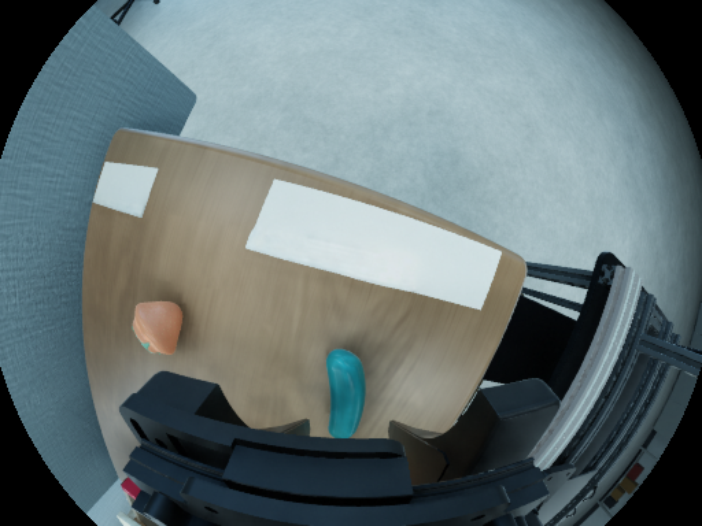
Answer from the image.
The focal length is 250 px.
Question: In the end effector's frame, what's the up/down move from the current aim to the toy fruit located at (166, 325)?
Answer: Nudge it 58 mm up.

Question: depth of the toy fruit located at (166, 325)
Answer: Close to 134 mm.

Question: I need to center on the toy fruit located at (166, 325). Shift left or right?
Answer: Looks like left.

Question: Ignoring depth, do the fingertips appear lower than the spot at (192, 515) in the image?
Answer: No.

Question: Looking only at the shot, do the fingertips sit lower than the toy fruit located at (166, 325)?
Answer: Yes.

